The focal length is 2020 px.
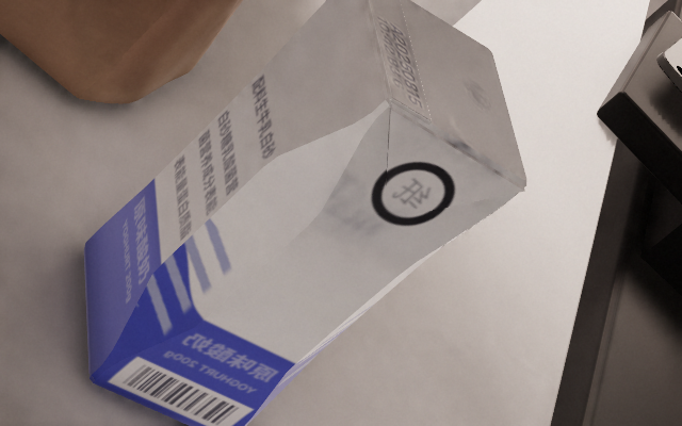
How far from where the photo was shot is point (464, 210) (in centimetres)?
42.5

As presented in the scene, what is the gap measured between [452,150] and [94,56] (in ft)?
0.429

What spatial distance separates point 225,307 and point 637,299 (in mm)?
338

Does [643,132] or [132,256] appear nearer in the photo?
[132,256]

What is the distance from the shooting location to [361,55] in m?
0.417

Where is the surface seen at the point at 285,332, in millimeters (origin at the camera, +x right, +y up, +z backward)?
(-12, -26, -442)

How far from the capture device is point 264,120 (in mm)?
429

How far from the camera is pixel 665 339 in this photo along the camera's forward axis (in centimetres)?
74.0

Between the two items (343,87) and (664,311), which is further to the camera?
(664,311)

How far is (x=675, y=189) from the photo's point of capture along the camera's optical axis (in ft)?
2.459

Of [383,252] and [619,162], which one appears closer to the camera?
[383,252]

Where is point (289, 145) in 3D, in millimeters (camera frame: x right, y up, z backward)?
(-11, 14, -418)

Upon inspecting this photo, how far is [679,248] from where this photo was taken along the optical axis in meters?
0.765

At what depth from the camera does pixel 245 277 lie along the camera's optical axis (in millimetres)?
429

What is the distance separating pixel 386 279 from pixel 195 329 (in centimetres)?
4.3

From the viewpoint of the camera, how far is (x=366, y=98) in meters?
0.409
